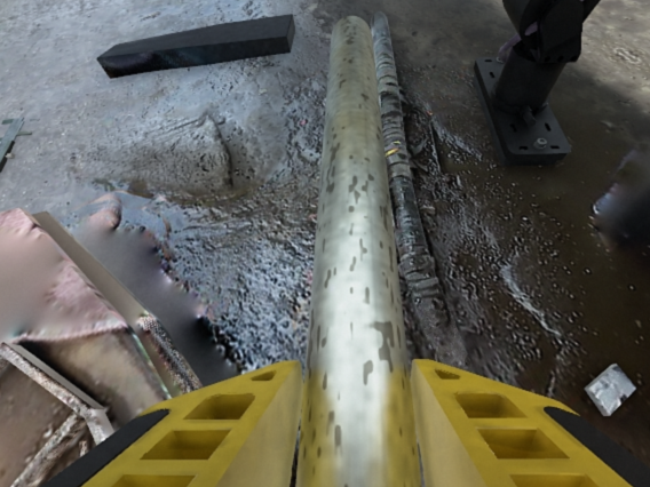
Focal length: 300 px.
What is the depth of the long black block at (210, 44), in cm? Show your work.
Real size ≈ 30.1 cm
Edges: (97, 61), (295, 32)
Apparent size = sqrt((295 - 97)^2 + (61 - 32)^2) = 200 px
Distance = focal length * real size / apparent size = 300 * 30.1 / 200 = 45.1 cm
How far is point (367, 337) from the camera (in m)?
0.087
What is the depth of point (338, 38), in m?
0.214
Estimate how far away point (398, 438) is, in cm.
7.6
